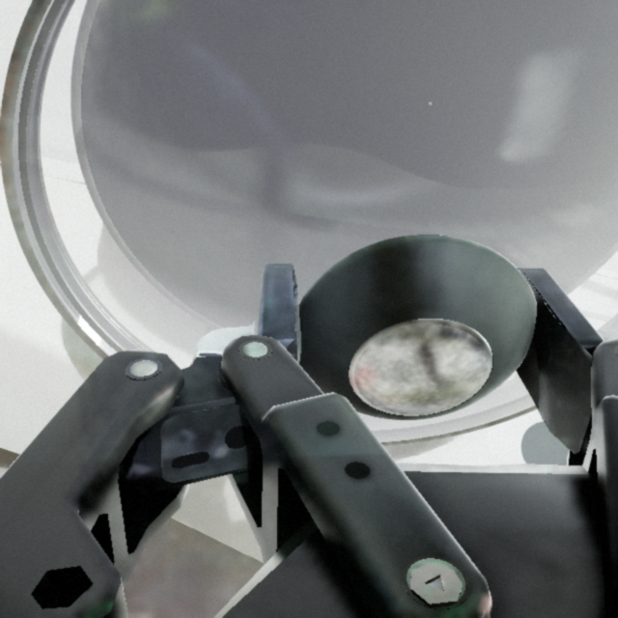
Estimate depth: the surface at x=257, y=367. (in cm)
11.7
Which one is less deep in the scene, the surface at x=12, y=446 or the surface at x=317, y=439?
surface at x=317, y=439
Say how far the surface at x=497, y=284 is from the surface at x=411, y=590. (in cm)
8.2
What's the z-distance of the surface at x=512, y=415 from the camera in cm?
23.9
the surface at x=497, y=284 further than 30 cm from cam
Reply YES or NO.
NO
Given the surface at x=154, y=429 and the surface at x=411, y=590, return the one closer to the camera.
surface at x=411, y=590
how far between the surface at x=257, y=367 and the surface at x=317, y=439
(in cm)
2.7
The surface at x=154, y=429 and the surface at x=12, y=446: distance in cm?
28.1
